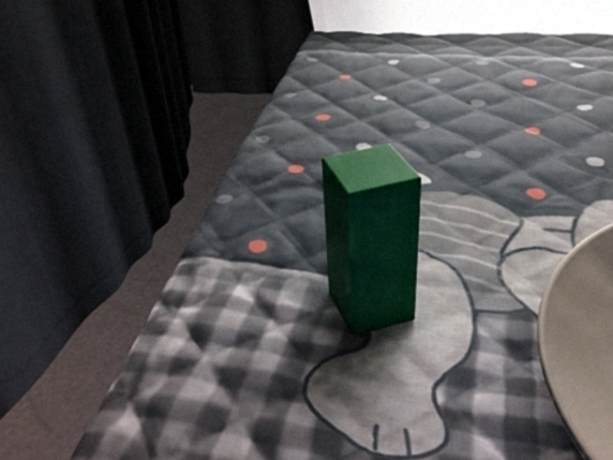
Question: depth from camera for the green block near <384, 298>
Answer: ~24.9 centimetres

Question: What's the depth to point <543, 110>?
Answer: ~40.3 centimetres

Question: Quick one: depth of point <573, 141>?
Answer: ~37.2 centimetres

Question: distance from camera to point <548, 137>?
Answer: ~37.8 centimetres

